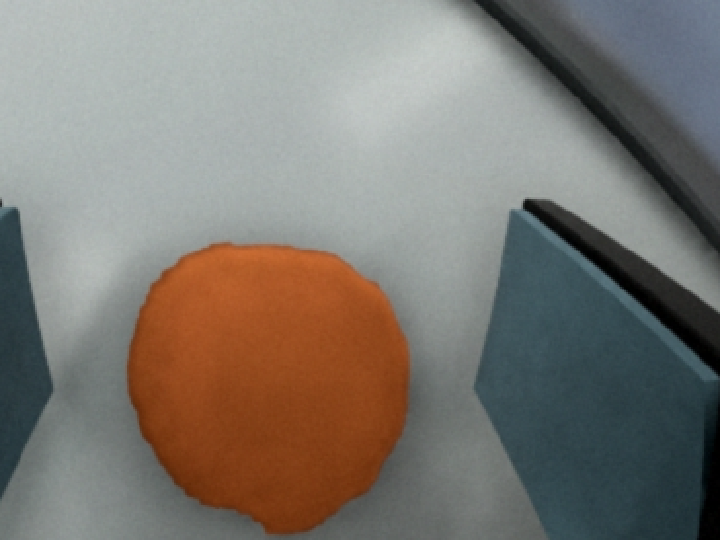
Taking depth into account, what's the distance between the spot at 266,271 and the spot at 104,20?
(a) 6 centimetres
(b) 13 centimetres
(a)
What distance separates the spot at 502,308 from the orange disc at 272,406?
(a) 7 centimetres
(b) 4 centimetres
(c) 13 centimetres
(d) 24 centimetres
(b)
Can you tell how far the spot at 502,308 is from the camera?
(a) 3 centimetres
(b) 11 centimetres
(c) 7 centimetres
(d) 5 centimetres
(c)
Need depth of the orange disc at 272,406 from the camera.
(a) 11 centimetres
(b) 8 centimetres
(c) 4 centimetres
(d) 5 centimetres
(b)
